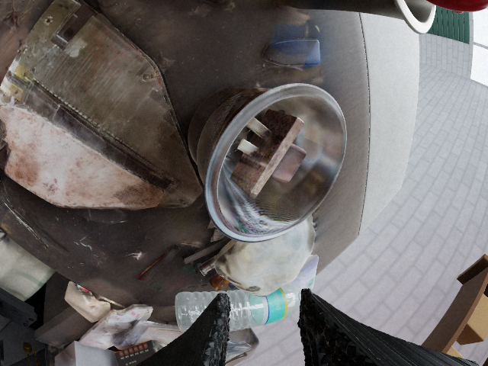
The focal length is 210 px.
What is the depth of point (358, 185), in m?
0.469
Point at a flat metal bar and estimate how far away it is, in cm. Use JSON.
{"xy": [219, 243], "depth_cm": 30.5}
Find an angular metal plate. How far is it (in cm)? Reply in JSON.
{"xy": [128, 149], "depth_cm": 16.8}
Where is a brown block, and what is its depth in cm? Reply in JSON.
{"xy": [257, 167], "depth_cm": 16.5}
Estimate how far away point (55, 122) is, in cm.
12.2
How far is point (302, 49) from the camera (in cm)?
20.6
